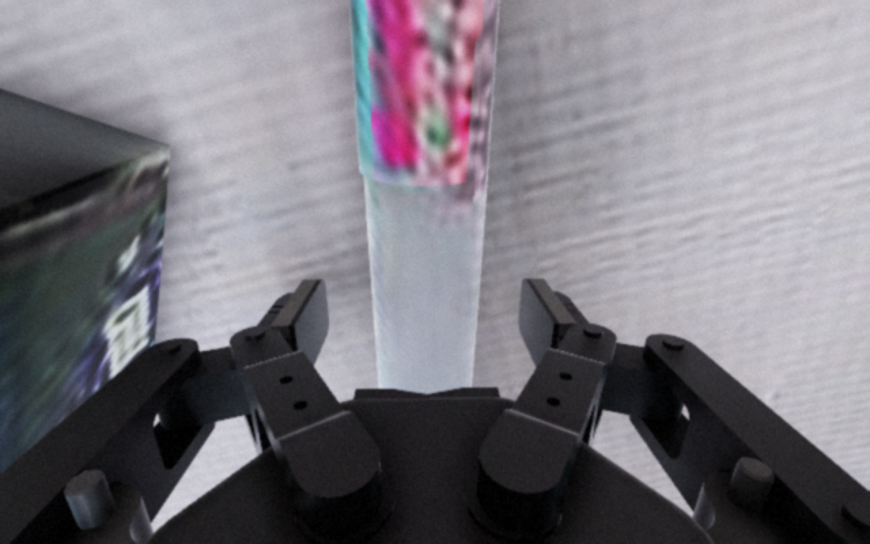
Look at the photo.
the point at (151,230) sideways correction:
10 centimeters to the left.
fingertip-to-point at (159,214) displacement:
10 centimeters to the left / 3 centimeters up / 1 centimeter forward.
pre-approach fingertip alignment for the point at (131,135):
10 centimeters to the left / 6 centimeters up.
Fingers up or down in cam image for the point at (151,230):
Up.
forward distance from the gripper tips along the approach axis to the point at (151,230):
1 centimeter.
